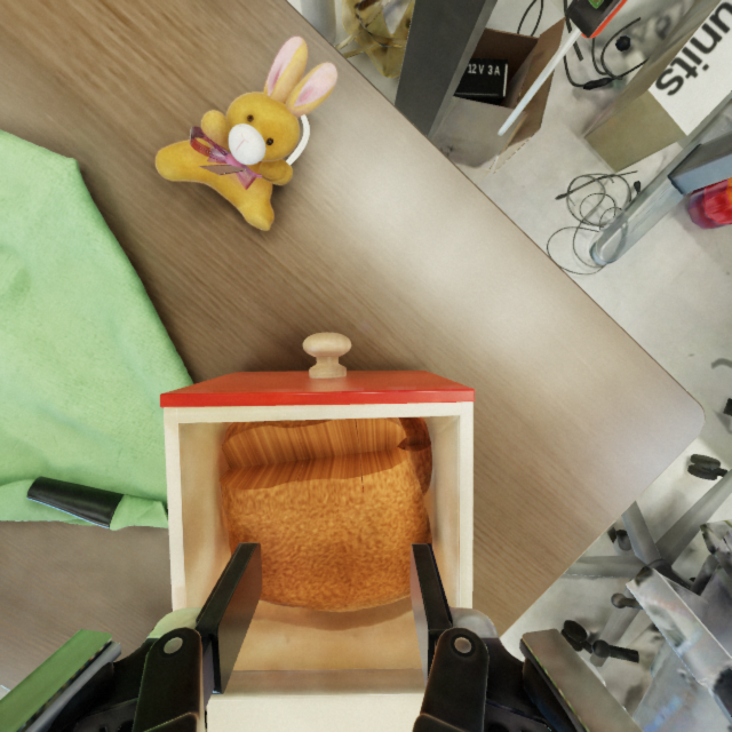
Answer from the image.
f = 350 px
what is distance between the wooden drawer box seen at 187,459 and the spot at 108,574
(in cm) 17 centimeters
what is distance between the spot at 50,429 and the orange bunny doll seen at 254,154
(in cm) 20 centimeters
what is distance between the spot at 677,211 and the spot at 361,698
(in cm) 122 centimeters
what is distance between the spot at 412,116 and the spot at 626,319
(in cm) 76 centimeters
